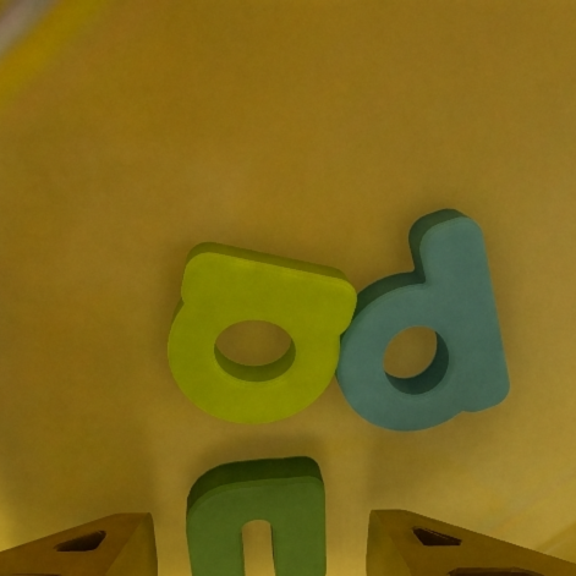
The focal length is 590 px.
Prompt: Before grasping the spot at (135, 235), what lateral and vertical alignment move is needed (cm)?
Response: 1.6 cm to the left, 4.8 cm up

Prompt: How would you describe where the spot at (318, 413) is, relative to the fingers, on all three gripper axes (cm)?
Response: 0.9 cm to the right, 1.8 cm up, 0.9 cm forward

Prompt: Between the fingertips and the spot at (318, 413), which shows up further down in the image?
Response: the fingertips

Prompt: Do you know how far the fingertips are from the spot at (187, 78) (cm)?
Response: roughly 6.8 cm

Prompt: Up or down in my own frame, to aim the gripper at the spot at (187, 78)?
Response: up

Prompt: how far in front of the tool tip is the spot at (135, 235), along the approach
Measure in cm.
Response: roughly 0.6 cm

